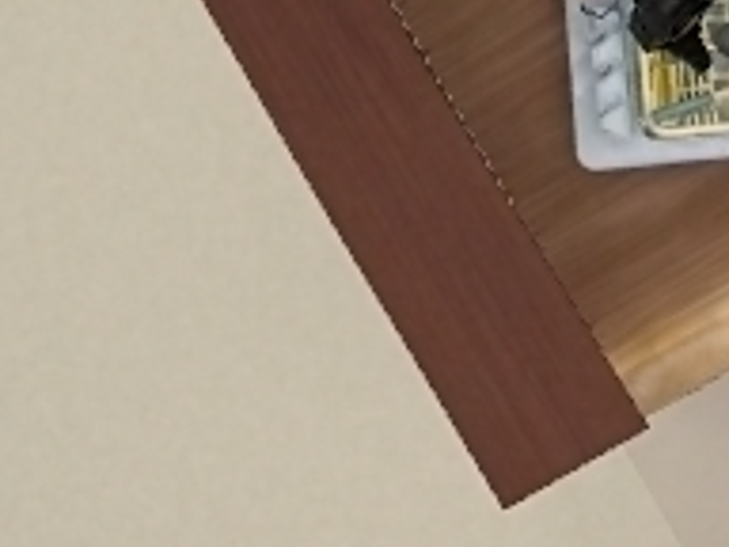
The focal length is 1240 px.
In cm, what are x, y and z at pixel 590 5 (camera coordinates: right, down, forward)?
(20.7, -24.6, 111.6)

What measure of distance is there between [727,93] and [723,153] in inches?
2.22

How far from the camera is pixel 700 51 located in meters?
0.984

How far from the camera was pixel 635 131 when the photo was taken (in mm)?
1111

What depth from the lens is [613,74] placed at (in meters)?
1.098

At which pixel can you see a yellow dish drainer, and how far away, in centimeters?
[666,81], 113.6 centimeters

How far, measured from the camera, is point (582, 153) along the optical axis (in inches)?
44.20

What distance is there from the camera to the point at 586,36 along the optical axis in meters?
1.107

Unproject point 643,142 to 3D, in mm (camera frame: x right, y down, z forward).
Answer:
(254, -119, 1110)

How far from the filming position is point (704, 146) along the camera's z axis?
1.099 metres

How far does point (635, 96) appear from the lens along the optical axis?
1.118 meters

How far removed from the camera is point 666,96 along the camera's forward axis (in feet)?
3.731
